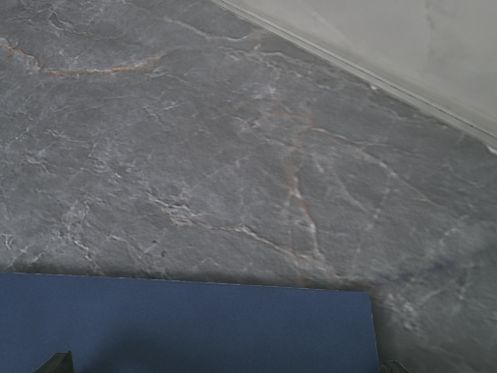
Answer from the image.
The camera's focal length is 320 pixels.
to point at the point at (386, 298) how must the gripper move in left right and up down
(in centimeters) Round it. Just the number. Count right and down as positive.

[6, -1]

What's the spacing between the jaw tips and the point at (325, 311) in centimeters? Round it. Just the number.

4

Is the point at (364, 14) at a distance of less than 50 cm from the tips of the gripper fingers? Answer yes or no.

Yes.

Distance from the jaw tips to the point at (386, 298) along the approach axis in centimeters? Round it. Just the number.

3

